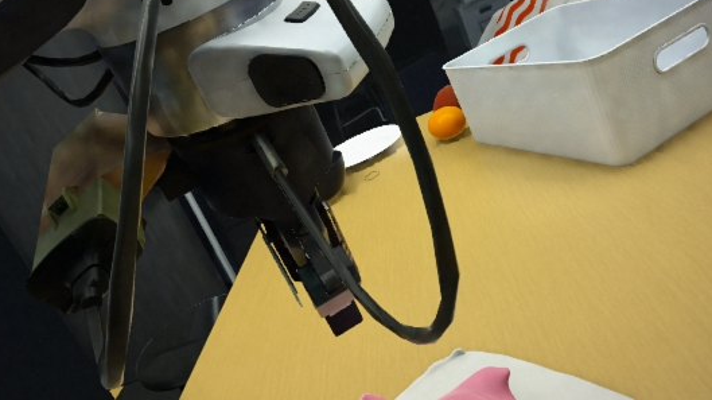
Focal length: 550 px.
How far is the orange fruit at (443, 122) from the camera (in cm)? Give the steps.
Real size ≈ 7.4 cm
Edges: (428, 122), (465, 122)
Apparent size = 465 - 428 = 37 px
Distance from the camera = focal length · real size / apparent size = 550 · 7.4 / 37 = 110.0 cm
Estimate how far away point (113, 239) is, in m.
0.203
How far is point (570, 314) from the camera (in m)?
0.523
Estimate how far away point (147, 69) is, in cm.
13.5
